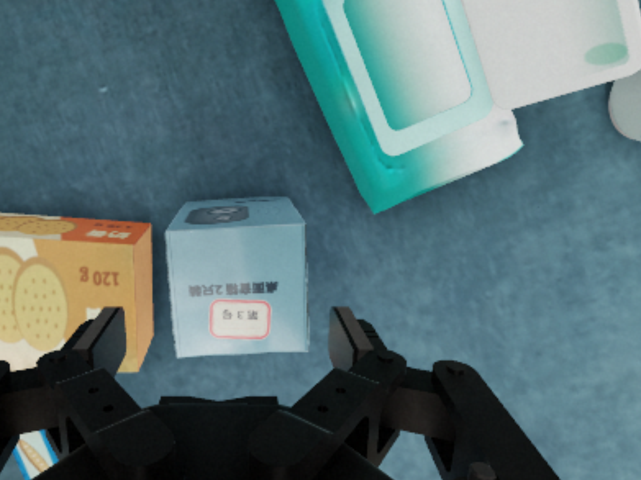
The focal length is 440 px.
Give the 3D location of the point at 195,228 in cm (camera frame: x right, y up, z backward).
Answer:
(-6.2, 0.6, -20.9)

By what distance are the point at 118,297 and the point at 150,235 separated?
53mm

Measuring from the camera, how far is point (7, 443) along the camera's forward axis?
11.0cm

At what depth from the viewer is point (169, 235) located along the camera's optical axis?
0.673 ft

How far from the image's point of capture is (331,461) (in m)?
0.10

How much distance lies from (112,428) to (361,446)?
0.06 meters

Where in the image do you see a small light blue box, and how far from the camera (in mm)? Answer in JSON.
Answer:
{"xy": [256, 258], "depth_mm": 216}

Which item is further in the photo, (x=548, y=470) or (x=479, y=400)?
(x=479, y=400)

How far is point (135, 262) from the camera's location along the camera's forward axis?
242mm

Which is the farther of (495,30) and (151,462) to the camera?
(495,30)

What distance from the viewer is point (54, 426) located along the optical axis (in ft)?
0.39

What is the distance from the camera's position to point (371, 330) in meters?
0.17

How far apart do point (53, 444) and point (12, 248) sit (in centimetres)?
15.7

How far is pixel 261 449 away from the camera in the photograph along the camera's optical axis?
3.29 inches

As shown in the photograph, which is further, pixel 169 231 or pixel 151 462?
pixel 169 231

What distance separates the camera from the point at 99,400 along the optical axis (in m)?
0.10

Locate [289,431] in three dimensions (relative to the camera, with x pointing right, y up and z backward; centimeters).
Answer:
(-0.7, -3.9, -8.9)

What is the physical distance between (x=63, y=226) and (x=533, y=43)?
0.28 metres
